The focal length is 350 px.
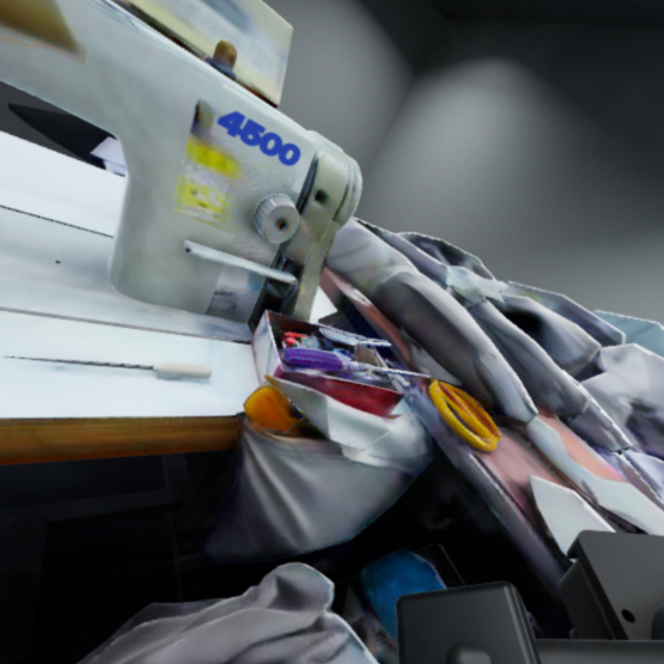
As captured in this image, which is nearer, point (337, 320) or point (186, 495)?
point (337, 320)

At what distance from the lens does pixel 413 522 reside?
4.114ft

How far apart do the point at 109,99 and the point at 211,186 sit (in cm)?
8.6

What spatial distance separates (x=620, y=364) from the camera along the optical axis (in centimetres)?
103.0

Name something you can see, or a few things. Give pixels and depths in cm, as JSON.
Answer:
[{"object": "purple handled screwdriver", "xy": [308, 358], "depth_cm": 32.0}, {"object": "sewing machine reverse lever", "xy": [278, 268], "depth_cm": 38.7}, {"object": "folded grey fabric", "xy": [427, 328], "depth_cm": 50.2}, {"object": "sewing machine stitch dial", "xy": [268, 213], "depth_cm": 33.2}, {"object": "grey hanging cloth pouch", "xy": [265, 487], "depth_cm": 30.3}]

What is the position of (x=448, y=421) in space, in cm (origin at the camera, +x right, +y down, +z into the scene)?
(13.2, 10.3, 38.3)

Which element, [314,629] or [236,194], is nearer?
[314,629]

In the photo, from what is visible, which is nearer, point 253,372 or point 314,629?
point 314,629

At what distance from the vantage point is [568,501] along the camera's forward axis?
350 mm

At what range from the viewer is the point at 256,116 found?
31.2 centimetres

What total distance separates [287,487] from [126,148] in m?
0.319

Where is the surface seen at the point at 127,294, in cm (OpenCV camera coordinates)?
(-20.3, -3.6, 35.4)

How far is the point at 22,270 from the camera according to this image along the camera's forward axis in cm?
31.4

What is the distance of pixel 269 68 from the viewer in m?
0.360

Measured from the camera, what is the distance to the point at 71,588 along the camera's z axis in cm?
68.8

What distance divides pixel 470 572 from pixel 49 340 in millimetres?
1450

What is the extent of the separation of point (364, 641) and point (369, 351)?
384 millimetres

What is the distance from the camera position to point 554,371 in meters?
0.579
